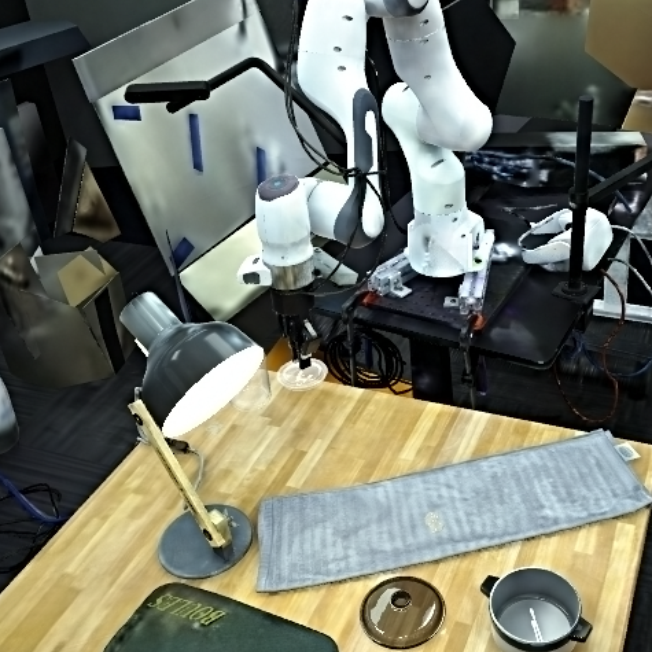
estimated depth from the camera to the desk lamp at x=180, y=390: 1.0m.
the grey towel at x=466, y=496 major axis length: 0.6m.
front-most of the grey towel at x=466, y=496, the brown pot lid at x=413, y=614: The brown pot lid.
